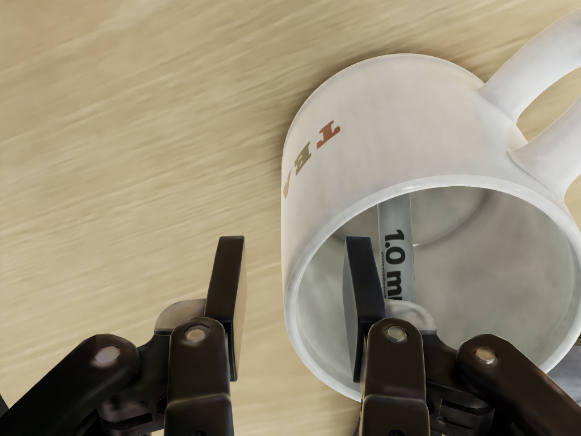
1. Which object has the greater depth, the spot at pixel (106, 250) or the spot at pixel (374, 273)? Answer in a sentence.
Between the spot at pixel (106, 250) and the spot at pixel (374, 273), the greater distance from the camera belongs to the spot at pixel (106, 250).
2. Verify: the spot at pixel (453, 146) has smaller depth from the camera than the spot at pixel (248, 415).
yes
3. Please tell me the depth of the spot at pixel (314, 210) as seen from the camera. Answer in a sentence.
Along the camera's viewing axis, the spot at pixel (314, 210) is 16.3 cm out.
